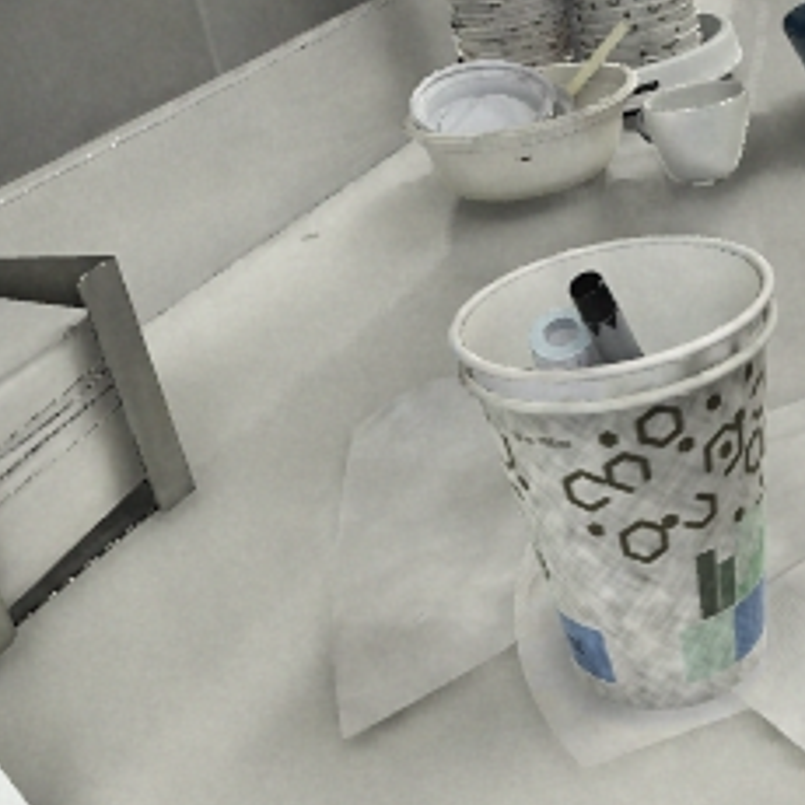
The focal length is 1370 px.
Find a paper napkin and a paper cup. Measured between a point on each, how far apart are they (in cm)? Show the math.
Paper napkin: pixel (453, 540), depth ≈ 52.2 cm
Paper cup: pixel (677, 334), depth ≈ 41.8 cm
Difference in the image plane ≈ 9.3 cm
Depth difference = 52.2 − 41.8 = 10.4 cm
Distance = √(difference in the image plane² + depth difference²) = √(9.3² + 10.4²) = 14.0 cm
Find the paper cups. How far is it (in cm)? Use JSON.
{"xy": [628, 544], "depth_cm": 37.8}
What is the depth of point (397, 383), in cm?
67.3
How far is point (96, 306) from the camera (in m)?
0.553
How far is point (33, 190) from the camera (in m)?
0.744
